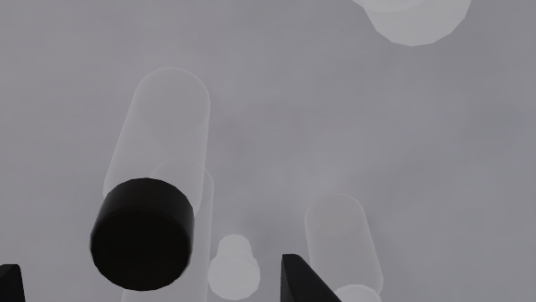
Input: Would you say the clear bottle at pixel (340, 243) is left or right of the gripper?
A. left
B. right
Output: B.
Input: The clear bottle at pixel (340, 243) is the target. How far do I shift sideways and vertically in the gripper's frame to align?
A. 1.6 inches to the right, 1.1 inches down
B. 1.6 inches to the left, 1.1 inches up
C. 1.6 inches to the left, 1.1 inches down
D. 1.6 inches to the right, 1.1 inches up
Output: A.
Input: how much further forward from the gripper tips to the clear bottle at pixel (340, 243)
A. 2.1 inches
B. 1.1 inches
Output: A.
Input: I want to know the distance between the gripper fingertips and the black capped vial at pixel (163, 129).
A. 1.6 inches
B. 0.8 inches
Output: A.
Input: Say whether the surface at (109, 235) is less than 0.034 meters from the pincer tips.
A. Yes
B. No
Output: A.
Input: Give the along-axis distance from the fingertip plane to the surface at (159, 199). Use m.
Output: 0.013 meters
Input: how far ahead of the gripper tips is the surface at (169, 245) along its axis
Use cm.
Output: 0.9 centimeters
